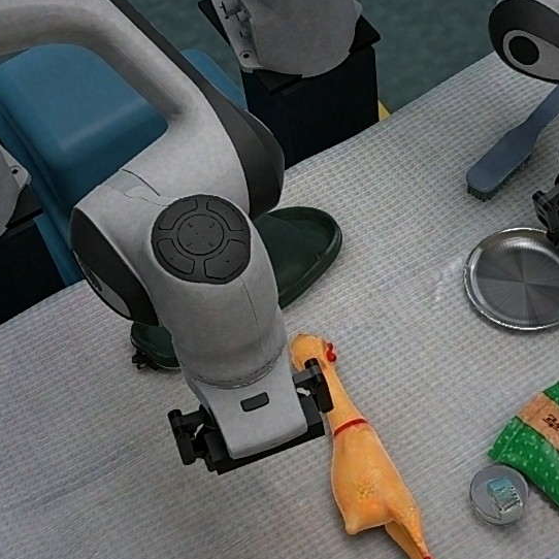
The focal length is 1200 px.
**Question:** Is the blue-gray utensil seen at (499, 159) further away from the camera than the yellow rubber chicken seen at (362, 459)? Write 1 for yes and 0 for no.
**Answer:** 1

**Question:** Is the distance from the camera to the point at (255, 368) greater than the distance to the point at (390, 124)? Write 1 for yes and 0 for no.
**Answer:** 0

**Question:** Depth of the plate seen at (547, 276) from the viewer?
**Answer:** Approx. 137 cm

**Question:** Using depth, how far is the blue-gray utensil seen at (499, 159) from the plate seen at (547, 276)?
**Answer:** Approx. 16 cm

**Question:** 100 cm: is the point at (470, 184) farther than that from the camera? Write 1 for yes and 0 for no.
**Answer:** 1

